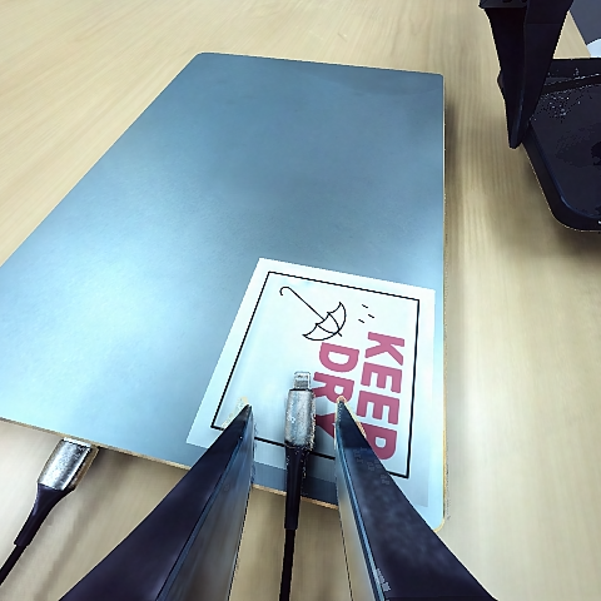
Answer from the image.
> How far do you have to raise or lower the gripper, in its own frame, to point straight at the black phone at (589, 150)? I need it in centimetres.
8.9 cm up
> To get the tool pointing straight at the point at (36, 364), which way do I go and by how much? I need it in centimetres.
11.2 cm to the left / 0.3 cm up
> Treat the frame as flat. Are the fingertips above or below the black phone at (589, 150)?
below
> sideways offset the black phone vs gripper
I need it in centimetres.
16.3 cm to the right
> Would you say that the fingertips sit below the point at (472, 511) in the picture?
no
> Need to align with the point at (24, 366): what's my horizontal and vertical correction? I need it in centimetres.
11.7 cm to the left / 0.2 cm up
